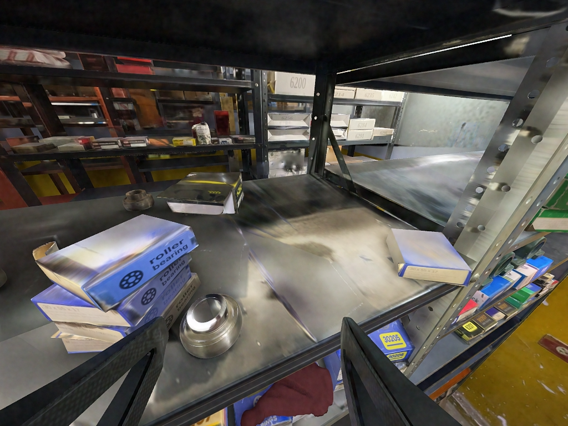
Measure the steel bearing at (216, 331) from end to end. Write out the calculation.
Real size ~ 4.4 cm
Edge pixels: (191, 305), (231, 346)
Apparent size = sqrt((231 - 191)**2 + (346 - 305)**2) = 57 px
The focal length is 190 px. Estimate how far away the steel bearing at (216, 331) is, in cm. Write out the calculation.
Distance from the camera = focal length * real size / apparent size = 190 * 4.4 / 57 = 14.7 cm
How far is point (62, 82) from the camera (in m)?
0.827
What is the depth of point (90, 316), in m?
0.125
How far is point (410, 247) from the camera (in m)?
0.234
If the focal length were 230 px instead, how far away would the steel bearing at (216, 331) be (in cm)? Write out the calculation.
Distance from the camera = focal length * real size / apparent size = 230 * 4.4 / 57 = 17.8 cm
